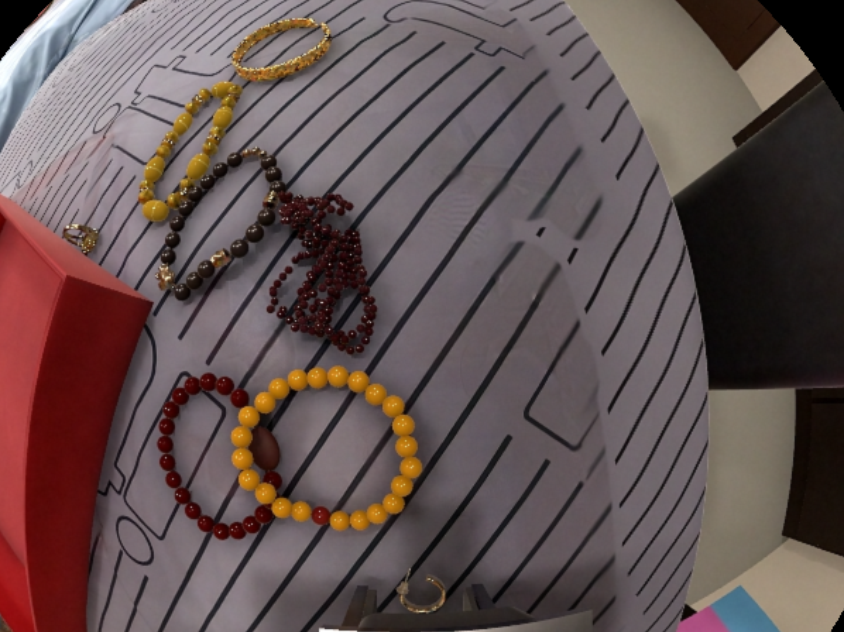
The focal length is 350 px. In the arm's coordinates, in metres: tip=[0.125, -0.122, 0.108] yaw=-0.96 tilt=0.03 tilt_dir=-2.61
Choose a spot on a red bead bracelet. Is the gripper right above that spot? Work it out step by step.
Red bead bracelet: pixel (203, 525)
Spot straight below the gripper: (418, 585)
Gap right in the picture ≈ -0.087 m
Gap up in the picture ≈ 0.022 m
Picture right, in the arm's axes = (cos(yaw), sin(yaw)) = (cos(-0.96), sin(-0.96)) = (0.574, -0.819)
Picture up, in the arm's axes = (-sin(yaw), cos(yaw)) = (0.819, 0.574)
Move = gap right × picture right + gap up × picture up = -0.087 × (0.574, -0.819) + 0.022 × (0.819, 0.574) = (-0.032, 0.084) m
Goal = tip + move = (0.125, -0.122) + (-0.032, 0.084) = (0.093, -0.038) m
Length of the move = √((-0.032)² + 0.084²) = 0.090 m
Lined up (within 0.02 m)? 0.090 ≥ 0.02, so no
